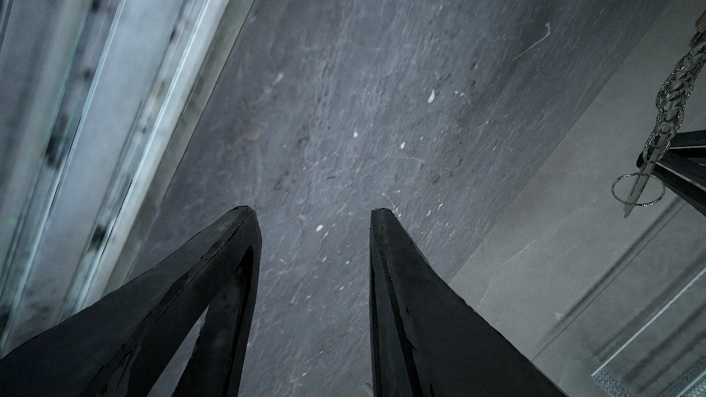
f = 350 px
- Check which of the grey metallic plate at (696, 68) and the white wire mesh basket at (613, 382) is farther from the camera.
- the white wire mesh basket
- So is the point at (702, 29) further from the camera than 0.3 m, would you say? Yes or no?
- no
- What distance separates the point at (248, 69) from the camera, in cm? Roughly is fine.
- 19 cm
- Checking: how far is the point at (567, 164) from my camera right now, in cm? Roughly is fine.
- 72 cm
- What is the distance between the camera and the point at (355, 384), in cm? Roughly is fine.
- 80 cm
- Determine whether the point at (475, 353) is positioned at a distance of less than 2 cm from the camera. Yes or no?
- no
